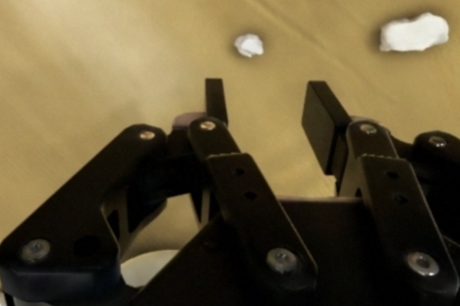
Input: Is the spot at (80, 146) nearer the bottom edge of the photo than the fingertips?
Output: Yep.
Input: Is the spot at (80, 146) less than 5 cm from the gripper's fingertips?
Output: Nope.
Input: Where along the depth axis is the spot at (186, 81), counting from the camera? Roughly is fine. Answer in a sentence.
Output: The range from the camera to the spot at (186, 81) is 22 cm.
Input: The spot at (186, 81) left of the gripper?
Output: Yep.
